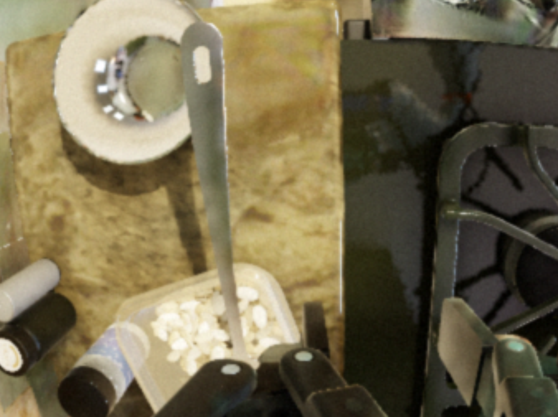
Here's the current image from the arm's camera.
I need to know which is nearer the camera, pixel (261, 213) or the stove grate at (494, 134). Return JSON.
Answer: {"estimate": "stove grate at (494, 134)"}
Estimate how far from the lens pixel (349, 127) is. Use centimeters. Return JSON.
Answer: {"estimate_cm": 36.7}
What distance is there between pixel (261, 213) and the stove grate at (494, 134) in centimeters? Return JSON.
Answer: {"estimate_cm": 18.8}
